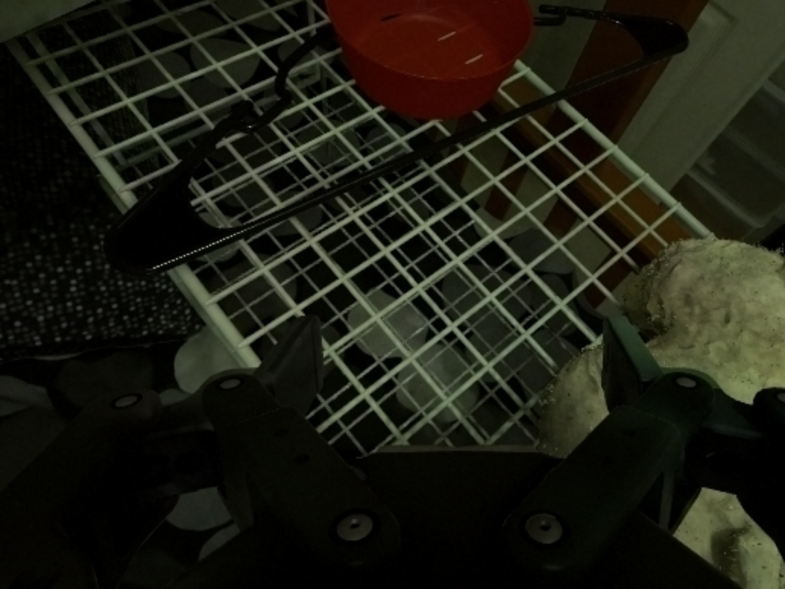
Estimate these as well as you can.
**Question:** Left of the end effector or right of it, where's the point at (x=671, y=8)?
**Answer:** Looks like right.

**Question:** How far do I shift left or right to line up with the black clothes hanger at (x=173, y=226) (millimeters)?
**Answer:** Just about 145mm left.

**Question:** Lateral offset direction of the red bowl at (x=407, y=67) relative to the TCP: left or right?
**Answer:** Left for the red bowl at (x=407, y=67).

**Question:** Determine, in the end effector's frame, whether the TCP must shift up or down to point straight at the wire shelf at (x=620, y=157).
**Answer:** The gripper should go up.

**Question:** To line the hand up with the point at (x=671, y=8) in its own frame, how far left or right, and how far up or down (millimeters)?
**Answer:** It's 179mm right and 139mm up in the gripper's frame.

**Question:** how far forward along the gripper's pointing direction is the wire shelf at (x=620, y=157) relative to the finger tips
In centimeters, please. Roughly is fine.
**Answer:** Approximately 19cm.

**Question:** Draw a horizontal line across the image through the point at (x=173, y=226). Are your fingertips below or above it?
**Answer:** The fingertips appear below the point at (x=173, y=226) in the image.

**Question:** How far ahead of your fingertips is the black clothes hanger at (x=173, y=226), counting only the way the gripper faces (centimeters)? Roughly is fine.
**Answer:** The black clothes hanger at (x=173, y=226): 10cm.

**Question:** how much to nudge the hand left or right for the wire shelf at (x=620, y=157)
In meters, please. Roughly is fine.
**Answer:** About 0.10m right, I think.

